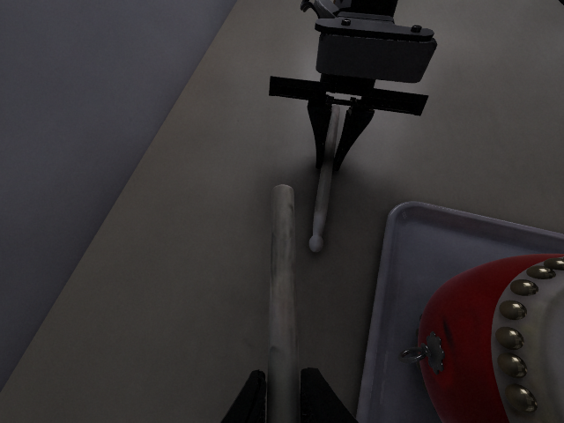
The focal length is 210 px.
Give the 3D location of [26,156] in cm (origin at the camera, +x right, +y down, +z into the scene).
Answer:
(-23.5, -5.1, 19.7)

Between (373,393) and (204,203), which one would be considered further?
(204,203)

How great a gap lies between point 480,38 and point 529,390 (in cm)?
55.8

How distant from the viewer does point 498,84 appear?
0.33 m

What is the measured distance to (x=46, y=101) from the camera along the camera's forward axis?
207 mm

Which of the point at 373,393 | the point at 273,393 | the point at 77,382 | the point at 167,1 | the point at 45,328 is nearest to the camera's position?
the point at 273,393

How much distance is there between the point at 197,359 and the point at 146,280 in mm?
100

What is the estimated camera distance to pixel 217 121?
34.8cm

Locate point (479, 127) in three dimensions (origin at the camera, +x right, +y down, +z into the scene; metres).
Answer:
(0.267, -0.114, 0.289)

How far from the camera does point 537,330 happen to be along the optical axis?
0.297 feet

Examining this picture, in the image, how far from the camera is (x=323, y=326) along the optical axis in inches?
7.66

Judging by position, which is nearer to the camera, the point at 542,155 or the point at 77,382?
the point at 77,382

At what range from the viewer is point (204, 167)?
0.30 metres

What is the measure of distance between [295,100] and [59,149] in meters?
0.31

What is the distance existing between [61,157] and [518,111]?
0.57m

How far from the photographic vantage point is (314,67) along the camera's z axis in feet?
1.30

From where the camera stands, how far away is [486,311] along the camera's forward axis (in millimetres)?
109
